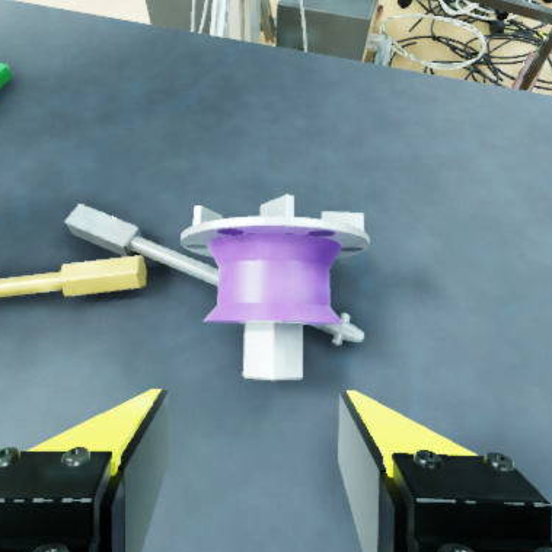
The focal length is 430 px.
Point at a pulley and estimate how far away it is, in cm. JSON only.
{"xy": [286, 254], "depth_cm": 14.3}
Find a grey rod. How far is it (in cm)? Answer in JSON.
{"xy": [92, 226], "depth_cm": 19.8}
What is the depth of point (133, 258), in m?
0.185
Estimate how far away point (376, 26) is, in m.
1.646
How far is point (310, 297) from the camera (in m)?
0.144
